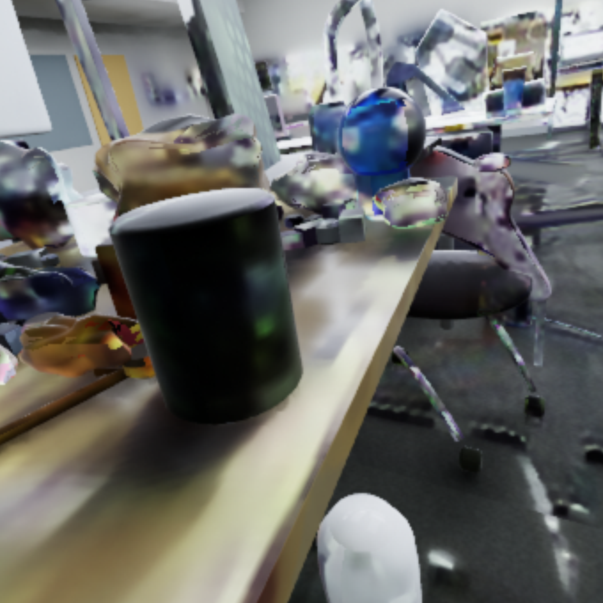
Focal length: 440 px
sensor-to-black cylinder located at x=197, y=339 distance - 18.6 centimetres
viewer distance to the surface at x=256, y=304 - 19.0 centimetres
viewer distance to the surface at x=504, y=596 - 86.3 centimetres
